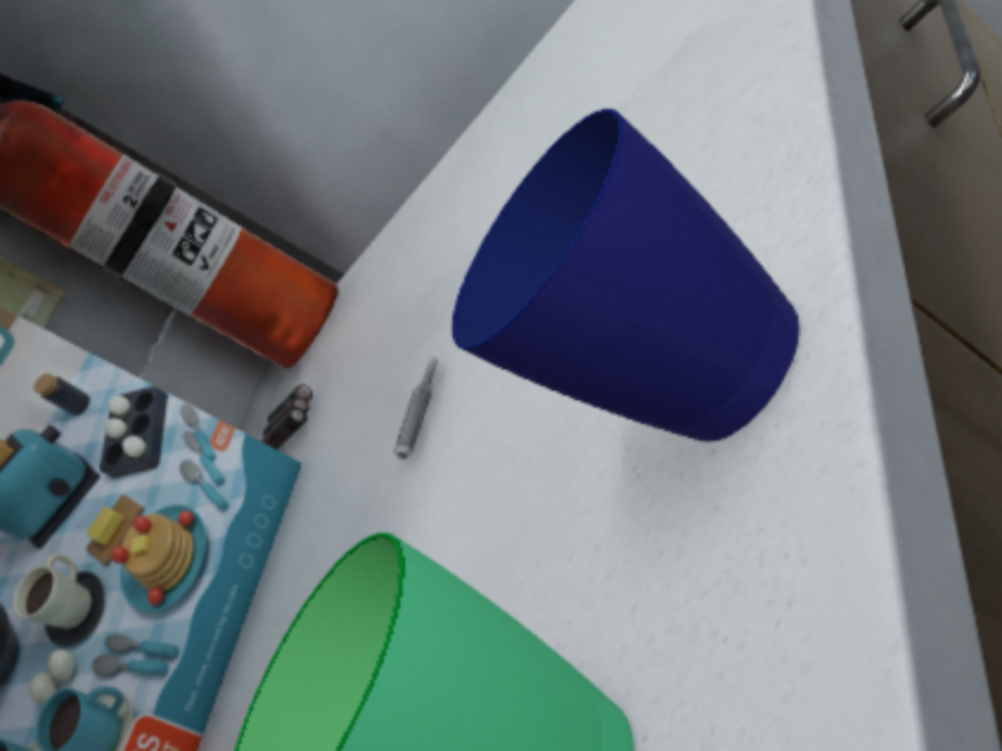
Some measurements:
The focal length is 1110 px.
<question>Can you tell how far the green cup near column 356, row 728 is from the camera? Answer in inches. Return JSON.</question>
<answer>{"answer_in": 9.0}</answer>
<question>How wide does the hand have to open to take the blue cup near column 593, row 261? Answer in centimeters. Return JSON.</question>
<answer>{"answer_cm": 6.6}</answer>
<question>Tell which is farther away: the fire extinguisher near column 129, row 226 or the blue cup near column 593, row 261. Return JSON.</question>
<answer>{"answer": "fire extinguisher"}</answer>
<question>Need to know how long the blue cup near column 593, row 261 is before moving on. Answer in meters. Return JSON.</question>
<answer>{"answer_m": 0.100}</answer>
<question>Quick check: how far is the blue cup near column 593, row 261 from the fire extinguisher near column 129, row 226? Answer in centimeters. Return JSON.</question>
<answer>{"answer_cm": 70.3}</answer>
